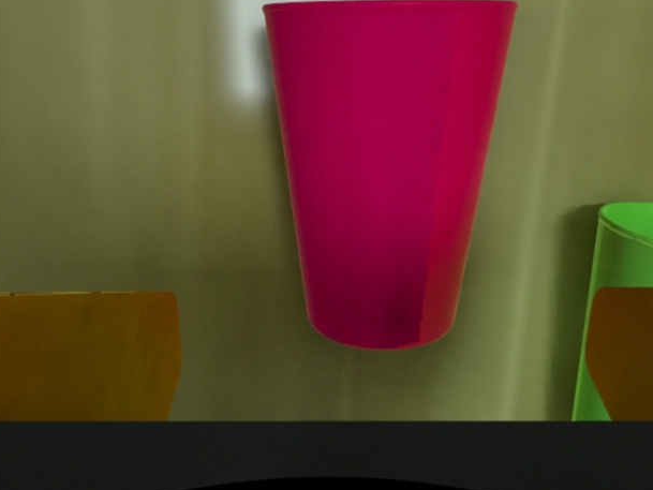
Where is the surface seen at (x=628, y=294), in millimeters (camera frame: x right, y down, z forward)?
(45, 7, 91)

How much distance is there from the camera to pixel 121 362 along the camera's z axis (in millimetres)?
77

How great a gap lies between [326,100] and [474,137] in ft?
0.12

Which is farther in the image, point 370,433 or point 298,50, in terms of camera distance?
point 298,50

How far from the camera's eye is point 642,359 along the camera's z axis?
0.288 ft

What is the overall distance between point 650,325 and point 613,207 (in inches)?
4.64

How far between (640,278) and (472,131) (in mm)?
65

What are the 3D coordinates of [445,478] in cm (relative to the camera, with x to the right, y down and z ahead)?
(0.3, 0.6, 1.7)

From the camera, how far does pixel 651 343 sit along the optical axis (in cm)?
8.6

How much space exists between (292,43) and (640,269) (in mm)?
106

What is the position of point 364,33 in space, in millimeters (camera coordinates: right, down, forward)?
(8, -43, 123)

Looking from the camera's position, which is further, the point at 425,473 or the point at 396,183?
the point at 396,183

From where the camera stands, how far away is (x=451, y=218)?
0.14 meters

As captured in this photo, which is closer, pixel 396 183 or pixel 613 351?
pixel 613 351

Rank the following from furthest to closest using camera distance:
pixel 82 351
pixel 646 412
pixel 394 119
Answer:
pixel 394 119 → pixel 646 412 → pixel 82 351

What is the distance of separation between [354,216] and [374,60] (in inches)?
1.39

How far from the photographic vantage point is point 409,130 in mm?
131

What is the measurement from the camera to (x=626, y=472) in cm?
1.7

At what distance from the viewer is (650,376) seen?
8.6cm

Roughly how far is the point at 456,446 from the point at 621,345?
8.6 cm

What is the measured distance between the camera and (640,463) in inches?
0.68

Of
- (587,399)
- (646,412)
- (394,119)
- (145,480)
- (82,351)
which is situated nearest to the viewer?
(145,480)

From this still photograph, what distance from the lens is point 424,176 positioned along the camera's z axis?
0.14m
